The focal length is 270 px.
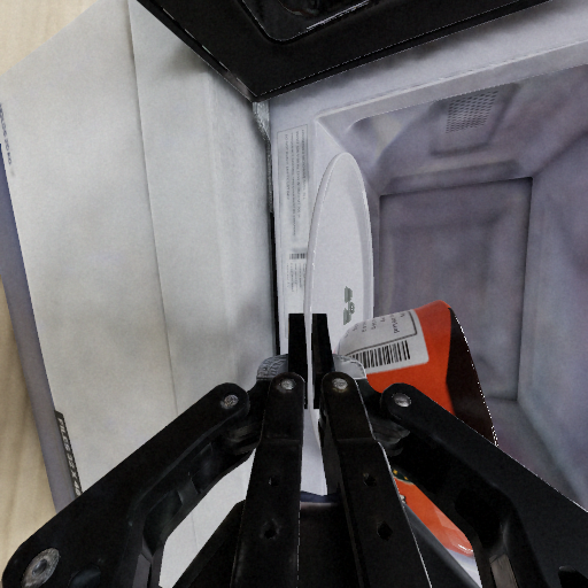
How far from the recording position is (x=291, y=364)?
0.100m

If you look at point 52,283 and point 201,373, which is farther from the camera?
point 52,283

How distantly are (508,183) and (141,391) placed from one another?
17.88 inches

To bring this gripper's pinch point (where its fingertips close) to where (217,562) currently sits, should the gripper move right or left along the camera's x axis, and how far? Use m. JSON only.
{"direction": "left", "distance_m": 0.022}

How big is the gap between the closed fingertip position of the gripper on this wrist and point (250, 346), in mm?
71

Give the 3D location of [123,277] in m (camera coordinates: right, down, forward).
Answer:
(-0.130, -0.013, 0.206)

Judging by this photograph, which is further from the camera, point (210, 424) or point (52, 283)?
point (52, 283)

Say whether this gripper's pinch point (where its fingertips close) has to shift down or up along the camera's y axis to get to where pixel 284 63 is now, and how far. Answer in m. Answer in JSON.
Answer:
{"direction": "up", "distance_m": 0.138}

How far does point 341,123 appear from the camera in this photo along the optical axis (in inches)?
7.22

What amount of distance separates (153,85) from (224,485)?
0.262 metres

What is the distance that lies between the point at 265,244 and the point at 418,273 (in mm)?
289

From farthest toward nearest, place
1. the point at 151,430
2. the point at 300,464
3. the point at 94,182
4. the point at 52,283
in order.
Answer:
1. the point at 52,283
2. the point at 151,430
3. the point at 94,182
4. the point at 300,464

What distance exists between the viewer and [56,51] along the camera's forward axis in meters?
0.199

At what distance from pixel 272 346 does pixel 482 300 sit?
322 millimetres

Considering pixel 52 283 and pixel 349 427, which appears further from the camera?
pixel 52 283

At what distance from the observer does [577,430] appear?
0.733 feet

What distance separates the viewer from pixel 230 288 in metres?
0.168

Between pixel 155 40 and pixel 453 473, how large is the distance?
239 millimetres

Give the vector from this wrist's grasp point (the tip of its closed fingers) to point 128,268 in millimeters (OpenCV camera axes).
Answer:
(-131, -37, 68)

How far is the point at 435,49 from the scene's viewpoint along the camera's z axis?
0.460ft

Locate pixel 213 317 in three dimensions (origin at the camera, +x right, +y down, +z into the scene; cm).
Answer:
(-5.2, 1.5, 17.2)

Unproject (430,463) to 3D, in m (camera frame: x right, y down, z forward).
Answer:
(0.044, 0.055, 0.088)

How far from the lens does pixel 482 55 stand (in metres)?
0.132

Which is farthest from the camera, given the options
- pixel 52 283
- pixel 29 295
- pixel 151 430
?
pixel 29 295

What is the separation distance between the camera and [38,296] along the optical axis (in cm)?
26.6

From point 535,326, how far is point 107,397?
458 mm

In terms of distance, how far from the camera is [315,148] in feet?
0.573
